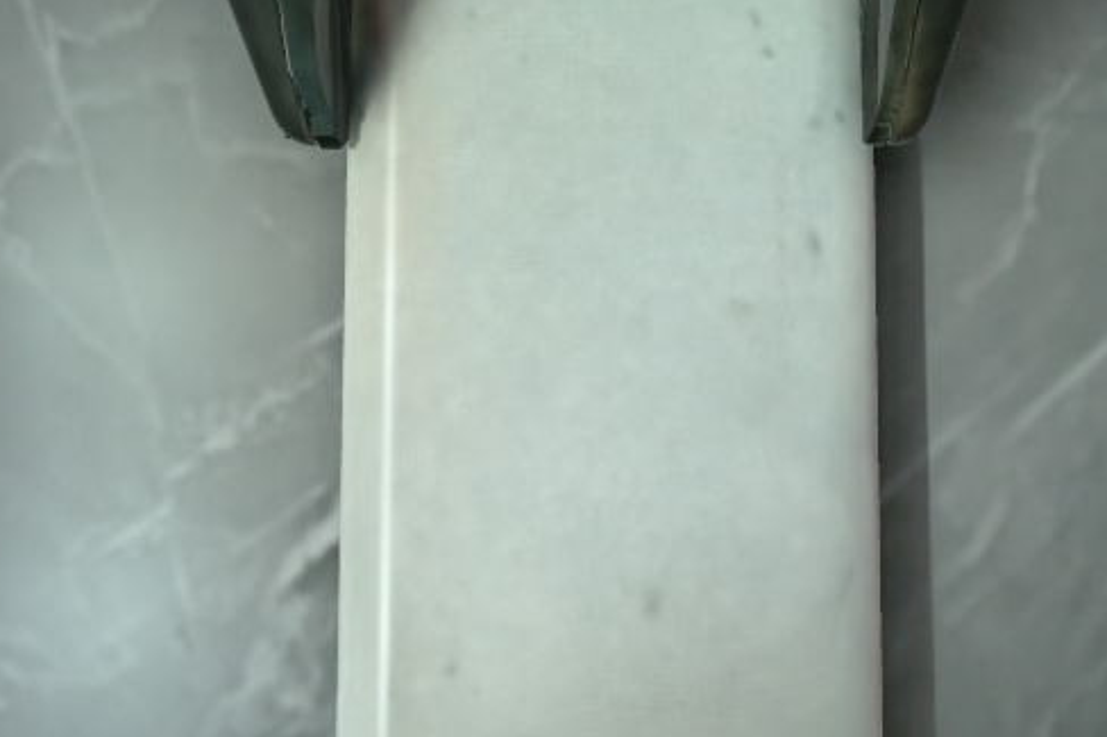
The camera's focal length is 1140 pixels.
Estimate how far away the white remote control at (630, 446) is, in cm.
10.9
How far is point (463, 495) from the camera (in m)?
0.107
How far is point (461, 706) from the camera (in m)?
0.105
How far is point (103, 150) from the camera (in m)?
0.128
